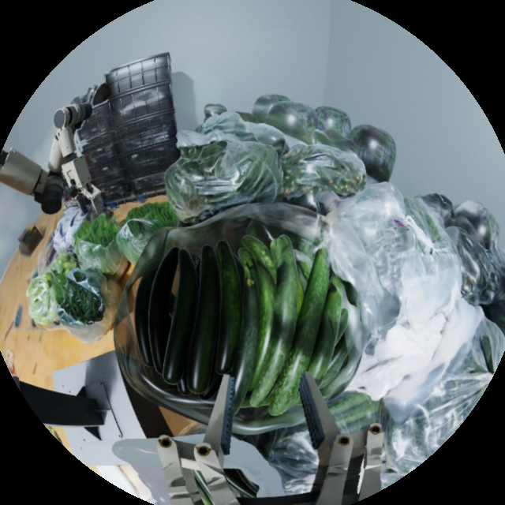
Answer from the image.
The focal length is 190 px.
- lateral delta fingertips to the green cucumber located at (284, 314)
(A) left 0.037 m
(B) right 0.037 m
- B
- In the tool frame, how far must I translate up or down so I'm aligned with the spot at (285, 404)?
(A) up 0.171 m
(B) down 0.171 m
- B
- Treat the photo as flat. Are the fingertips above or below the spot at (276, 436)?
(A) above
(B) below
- A
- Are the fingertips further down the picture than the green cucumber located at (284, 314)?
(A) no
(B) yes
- B
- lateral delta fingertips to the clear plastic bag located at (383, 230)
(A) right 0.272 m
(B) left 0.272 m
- A
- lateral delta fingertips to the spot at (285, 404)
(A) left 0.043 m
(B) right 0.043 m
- B
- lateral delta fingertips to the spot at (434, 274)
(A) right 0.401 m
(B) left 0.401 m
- A
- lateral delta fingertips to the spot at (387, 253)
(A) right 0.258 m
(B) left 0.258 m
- A
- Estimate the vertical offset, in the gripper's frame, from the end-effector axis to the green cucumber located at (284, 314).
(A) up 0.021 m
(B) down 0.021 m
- B
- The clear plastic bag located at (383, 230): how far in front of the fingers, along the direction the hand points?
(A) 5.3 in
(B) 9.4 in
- B
